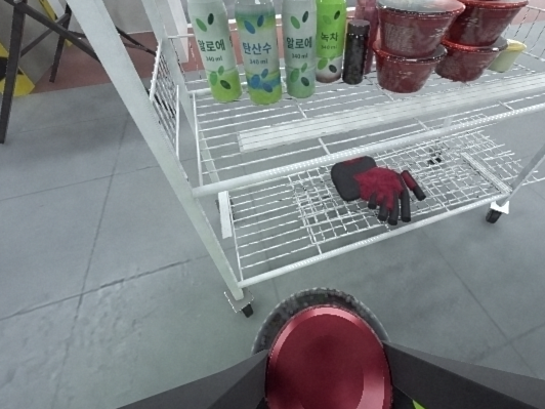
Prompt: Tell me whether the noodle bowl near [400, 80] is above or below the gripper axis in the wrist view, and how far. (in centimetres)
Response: Up 25.8 cm.

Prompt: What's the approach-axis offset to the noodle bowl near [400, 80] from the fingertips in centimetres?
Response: Approx. 31.3 cm.

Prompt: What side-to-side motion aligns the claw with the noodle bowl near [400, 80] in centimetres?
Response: Right 15.0 cm.

